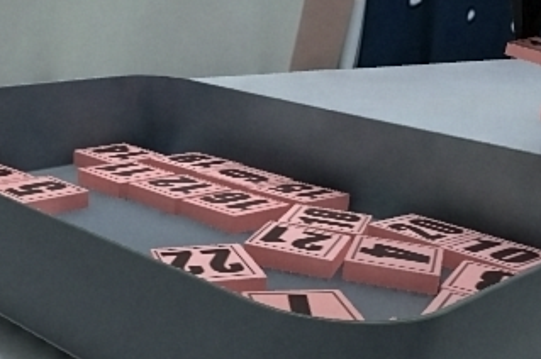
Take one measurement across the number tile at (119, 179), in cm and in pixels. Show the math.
Real span ≈ 3.8 cm
Opposite edges: (83, 185), (171, 172)
Span in pixels = √((171 - 83)² + (185 - 172)²) = 89 px
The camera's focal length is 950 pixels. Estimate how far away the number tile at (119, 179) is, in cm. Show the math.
Distance = focal length · real span / span in pixels = 950 · 3.8 / 89 = 40.6 cm
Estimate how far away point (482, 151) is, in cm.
35.0
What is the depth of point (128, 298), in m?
0.221
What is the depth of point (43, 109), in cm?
43.1
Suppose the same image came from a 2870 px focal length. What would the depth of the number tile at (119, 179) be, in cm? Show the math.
Distance = focal length · real span / span in pixels = 2870 · 3.8 / 89 = 122.5 cm
